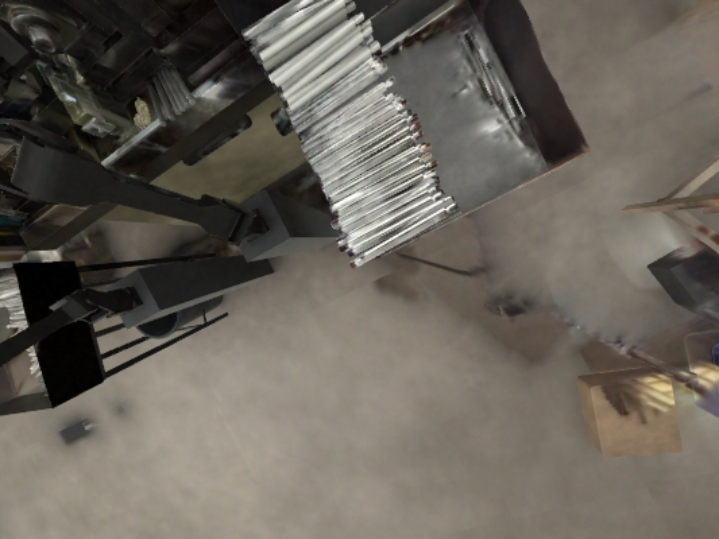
0.7 meters: is the rod near column 397, row 148 farther than that from the camera? True or false?
false
Let me know the depth of the spot at pixel column 317, row 38.
It's about 0.424 meters away.
Distance from the rod near column 397, row 148 to the spot at pixel column 316, row 418?
My estimate is 1.718 meters.
Report the depth difference of the spot at pixel column 316, row 418 with respect to the spot at pixel column 559, row 34.
by 0.337 meters
What's the as-the-crow-flies distance from the spot at pixel column 336, row 225 to the spot at pixel column 317, row 38?
Straight line: 0.312 meters.
Estimate how far from the lens the spot at pixel column 142, row 119 is.
About 0.619 meters.
How far into the scene is the spot at pixel column 385, row 345, counting from the camera?
Depth: 1.555 meters.
